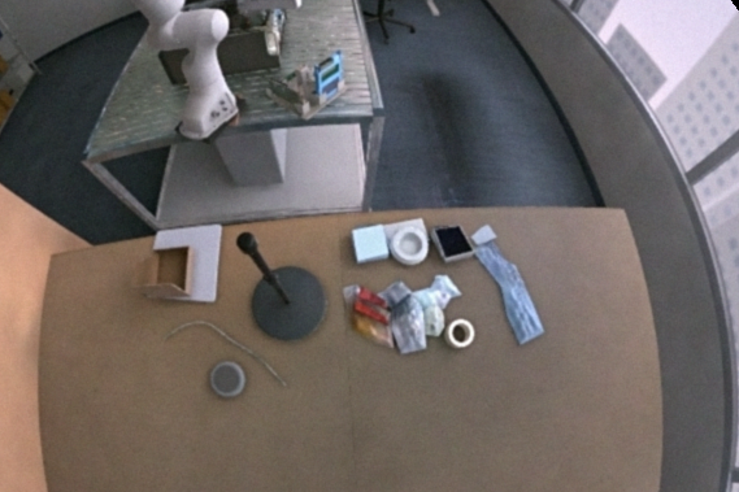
The small box near (x=373, y=240) is roughly 9.2 centimeters across.
For the round white holder near (x=412, y=252), the width is 11.6 centimeters.
In camera coordinates, the stand near (x=278, y=301) has a depth of 86.1 centimeters.
